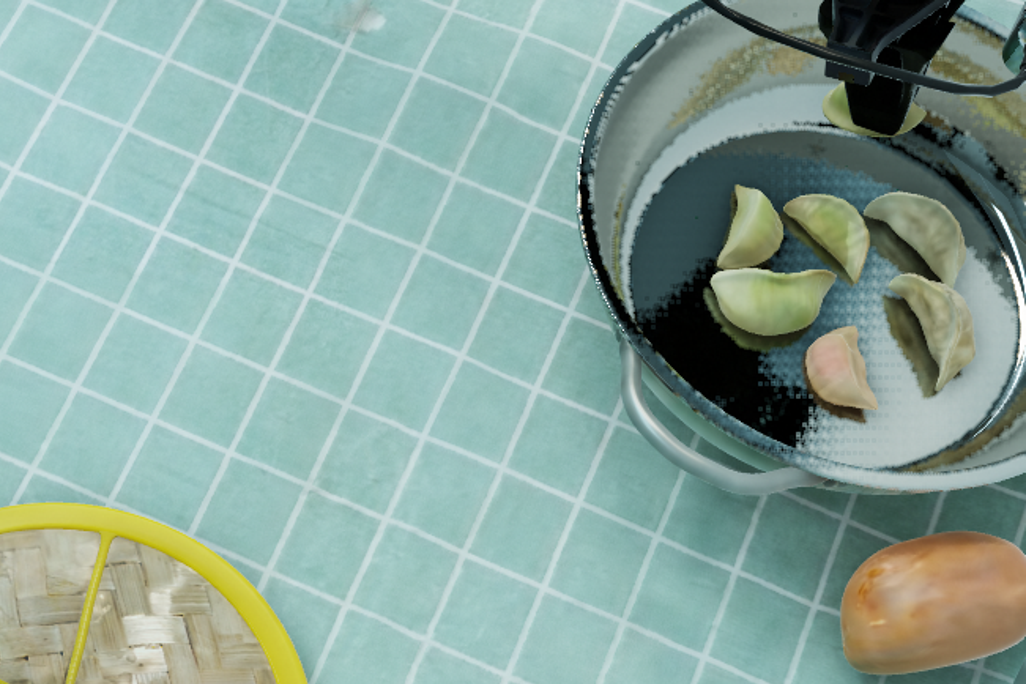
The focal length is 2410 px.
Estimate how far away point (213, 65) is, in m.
1.214
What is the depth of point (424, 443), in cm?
112.7
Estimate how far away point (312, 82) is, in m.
1.214
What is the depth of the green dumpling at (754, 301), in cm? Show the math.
Actual size ≈ 4.9 cm
Edges: (717, 300), (821, 303)
Apparent size = √((821 - 717)² + (303 - 300)²) = 104 px
Depth = focal length × actual size / apparent size = 2410 × 4.9 / 104 = 113.5 cm
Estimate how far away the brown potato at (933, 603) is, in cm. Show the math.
Actual size ≈ 6.1 cm
Edges: (923, 536), (944, 666)
Apparent size = √((944 - 923)² + (666 - 536)²) = 132 px
Depth = focal length × actual size / apparent size = 2410 × 6.1 / 132 = 111.4 cm
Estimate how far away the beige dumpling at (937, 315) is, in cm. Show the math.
Actual size ≈ 4.9 cm
Edges: (919, 276), (961, 368)
Apparent size = √((961 - 919)² + (368 - 276)²) = 101 px
Depth = focal length × actual size / apparent size = 2410 × 4.9 / 101 = 116.9 cm
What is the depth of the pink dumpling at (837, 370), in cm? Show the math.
Actual size ≈ 3.6 cm
Edges: (827, 333), (847, 406)
Apparent size = √((847 - 827)² + (406 - 333)²) = 76 px
Depth = focal length × actual size / apparent size = 2410 × 3.6 / 76 = 114.2 cm
